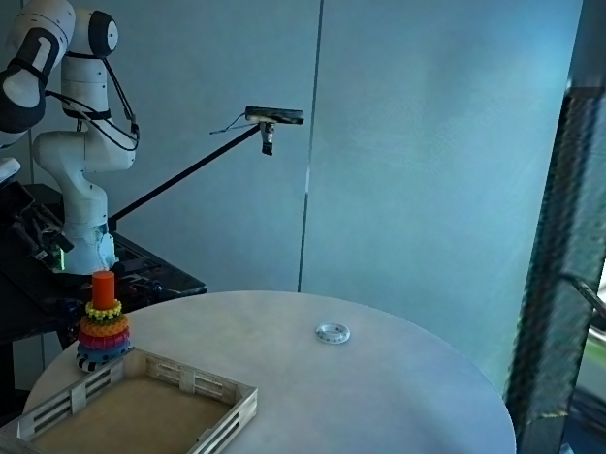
Q1. What's the depth of the magenta ring seen at x=118, y=341 in this frame?
A) 0.51 m
B) 1.08 m
A1. B

Q2. How much extra distance from the camera does the spot at x=93, y=235 have compared with the wooden tray seen at x=151, y=443?
A) 0.32 m
B) 0.63 m
A2. B

Q3. How much farther into the scene does the clear ring seen at x=343, y=336 lie than the orange stacking post seen at x=100, y=279?
A) 0.22 m
B) 0.13 m
A3. A

